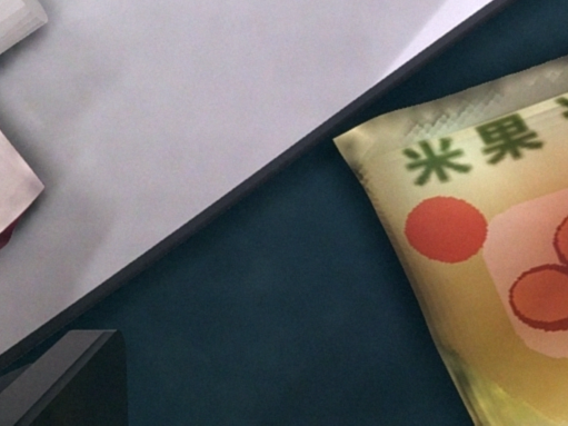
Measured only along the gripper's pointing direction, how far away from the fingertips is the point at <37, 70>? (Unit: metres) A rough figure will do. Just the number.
0.07
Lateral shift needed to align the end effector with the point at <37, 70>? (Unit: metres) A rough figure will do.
left by 0.08
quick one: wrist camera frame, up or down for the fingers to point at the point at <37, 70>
up
